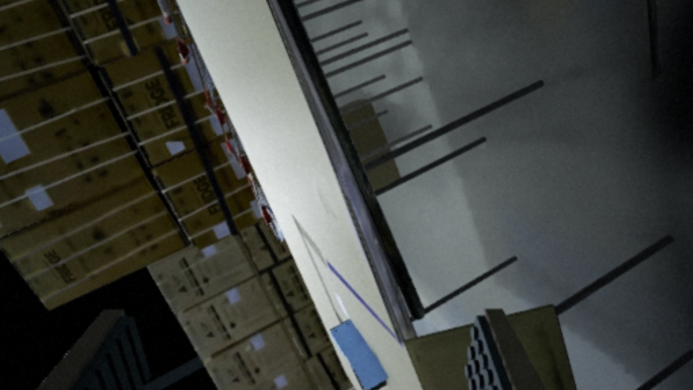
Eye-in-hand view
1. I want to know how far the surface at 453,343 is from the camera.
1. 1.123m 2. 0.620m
2. 0.620m
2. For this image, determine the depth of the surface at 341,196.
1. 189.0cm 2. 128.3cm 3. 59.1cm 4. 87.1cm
3. 59.1cm
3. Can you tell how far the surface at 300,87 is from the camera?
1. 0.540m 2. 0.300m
1. 0.540m
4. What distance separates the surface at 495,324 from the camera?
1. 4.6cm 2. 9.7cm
2. 9.7cm
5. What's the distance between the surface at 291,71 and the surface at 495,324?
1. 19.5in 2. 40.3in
1. 19.5in
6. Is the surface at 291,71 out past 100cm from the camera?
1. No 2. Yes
1. No
